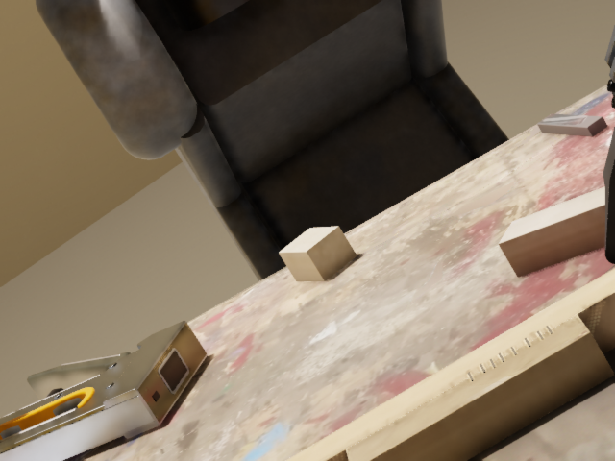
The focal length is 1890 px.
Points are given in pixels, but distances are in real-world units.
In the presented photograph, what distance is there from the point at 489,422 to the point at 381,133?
0.705 meters

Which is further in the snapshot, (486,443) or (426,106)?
(426,106)

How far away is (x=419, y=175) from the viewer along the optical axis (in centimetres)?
138.6

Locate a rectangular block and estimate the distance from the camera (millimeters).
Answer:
(583, 218), 847 millimeters

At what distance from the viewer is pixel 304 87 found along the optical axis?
131.2 centimetres

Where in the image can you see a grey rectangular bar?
[550,124]

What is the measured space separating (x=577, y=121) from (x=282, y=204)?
0.419 metres

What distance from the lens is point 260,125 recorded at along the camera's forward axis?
132.9 centimetres

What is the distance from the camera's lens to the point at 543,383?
720 millimetres

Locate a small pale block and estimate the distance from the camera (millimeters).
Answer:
(307,254), 1032 millimeters

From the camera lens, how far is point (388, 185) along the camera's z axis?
54.68 inches

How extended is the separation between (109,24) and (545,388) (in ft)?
1.813

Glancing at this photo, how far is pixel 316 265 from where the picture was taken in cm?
103.4

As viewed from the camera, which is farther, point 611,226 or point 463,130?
point 463,130

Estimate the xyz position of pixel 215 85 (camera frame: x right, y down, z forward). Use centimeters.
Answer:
(-6.1, -9.6, 125.0)

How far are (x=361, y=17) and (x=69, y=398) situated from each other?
1.222 ft

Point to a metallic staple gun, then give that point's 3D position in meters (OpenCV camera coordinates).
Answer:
[86,400], at (-0.116, 0.090, 0.995)

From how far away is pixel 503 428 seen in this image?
2.374 ft

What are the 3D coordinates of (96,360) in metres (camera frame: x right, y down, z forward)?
(-0.119, 0.073, 1.061)

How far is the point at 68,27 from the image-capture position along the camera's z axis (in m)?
1.197

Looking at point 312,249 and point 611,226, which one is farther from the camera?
point 312,249
